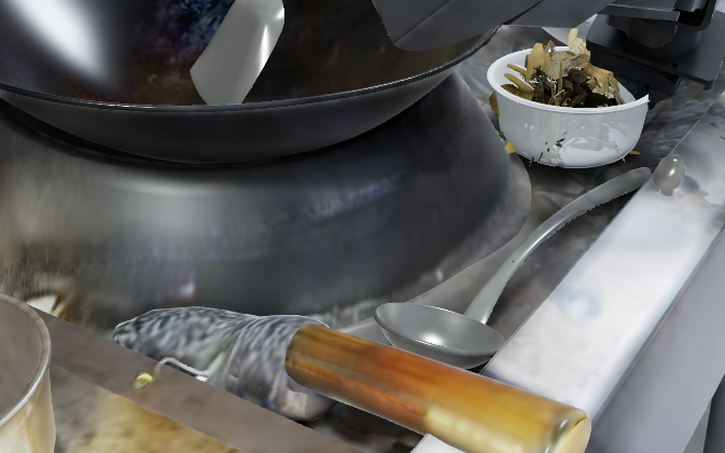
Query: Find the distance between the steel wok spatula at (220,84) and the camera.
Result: 80.3 cm
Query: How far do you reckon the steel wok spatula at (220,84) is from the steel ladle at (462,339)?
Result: 28.7 cm
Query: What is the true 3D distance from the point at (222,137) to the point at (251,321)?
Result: 11.6 cm
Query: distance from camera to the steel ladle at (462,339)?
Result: 67.0 cm
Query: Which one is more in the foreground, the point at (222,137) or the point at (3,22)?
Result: the point at (222,137)
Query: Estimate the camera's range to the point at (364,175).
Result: 71.8 cm
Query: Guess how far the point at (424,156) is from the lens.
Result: 74.5 cm
